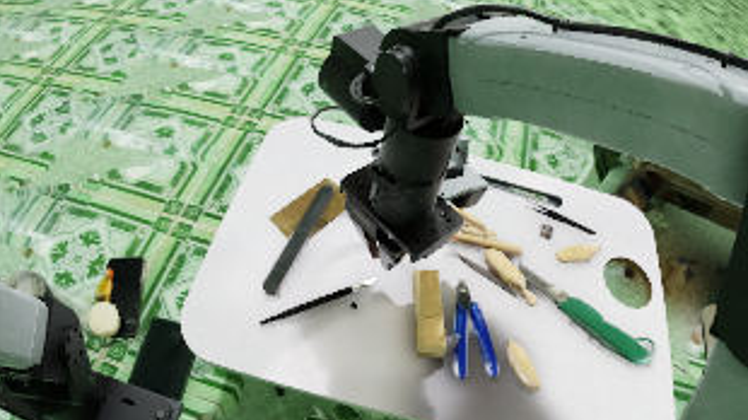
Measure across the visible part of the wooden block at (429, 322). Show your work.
Actual span: about 9.6 cm
Opposite edges: (425, 270), (432, 356)
Apparent span = sqrt((432 - 425)^2 + (356 - 270)^2) = 86 px
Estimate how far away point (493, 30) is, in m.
0.257
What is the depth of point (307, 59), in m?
1.168
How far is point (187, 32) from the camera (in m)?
1.180
